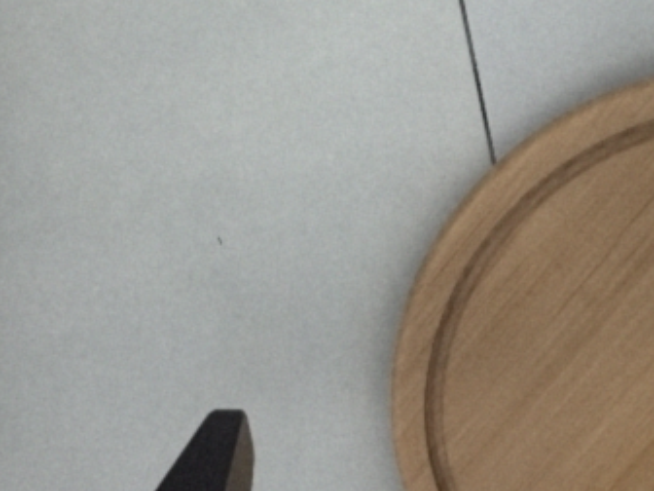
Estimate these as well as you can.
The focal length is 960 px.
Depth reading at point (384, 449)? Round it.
29 centimetres

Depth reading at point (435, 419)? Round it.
28 centimetres

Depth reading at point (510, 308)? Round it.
26 centimetres

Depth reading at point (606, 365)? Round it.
27 centimetres

